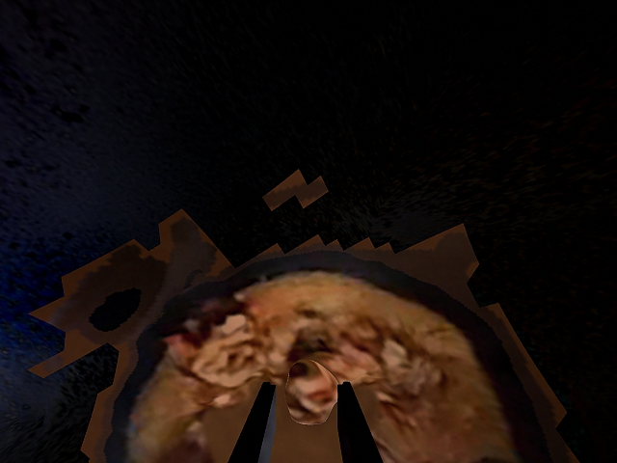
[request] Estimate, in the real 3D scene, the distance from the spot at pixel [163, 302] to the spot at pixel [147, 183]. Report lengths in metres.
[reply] 0.062 m
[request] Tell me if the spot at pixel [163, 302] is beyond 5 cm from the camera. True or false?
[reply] true
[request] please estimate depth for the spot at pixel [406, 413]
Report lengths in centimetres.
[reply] 10.5 cm
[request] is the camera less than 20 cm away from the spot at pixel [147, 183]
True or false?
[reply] true
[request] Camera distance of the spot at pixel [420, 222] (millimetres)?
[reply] 89 mm
